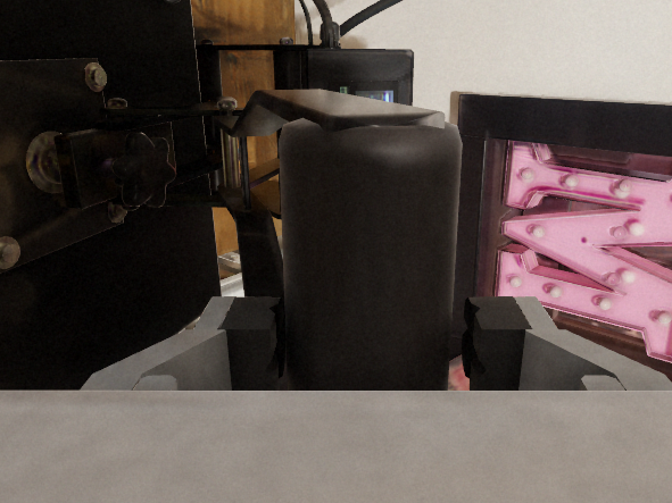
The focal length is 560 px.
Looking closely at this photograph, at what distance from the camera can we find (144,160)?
0.367 metres

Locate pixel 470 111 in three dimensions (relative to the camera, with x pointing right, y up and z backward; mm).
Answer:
(155, 161, -641)

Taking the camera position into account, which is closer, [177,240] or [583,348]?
[583,348]

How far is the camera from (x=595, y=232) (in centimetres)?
63.3

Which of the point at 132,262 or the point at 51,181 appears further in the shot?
the point at 132,262

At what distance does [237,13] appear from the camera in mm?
731

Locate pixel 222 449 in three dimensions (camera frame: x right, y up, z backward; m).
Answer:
(-0.012, -0.022, -0.062)

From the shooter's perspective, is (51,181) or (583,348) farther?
(51,181)

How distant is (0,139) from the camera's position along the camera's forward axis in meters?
0.358

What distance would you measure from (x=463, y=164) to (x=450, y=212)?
0.583 metres

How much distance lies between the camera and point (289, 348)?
11.8 centimetres

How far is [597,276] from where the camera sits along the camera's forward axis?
64.5cm

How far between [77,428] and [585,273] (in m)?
0.667

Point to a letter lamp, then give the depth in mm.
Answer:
[636, 200], 595 mm

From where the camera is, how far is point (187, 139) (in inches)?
21.26

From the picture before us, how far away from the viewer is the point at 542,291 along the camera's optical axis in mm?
696

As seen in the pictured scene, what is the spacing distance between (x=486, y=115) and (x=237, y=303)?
1.875ft

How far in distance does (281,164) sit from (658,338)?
0.639 metres
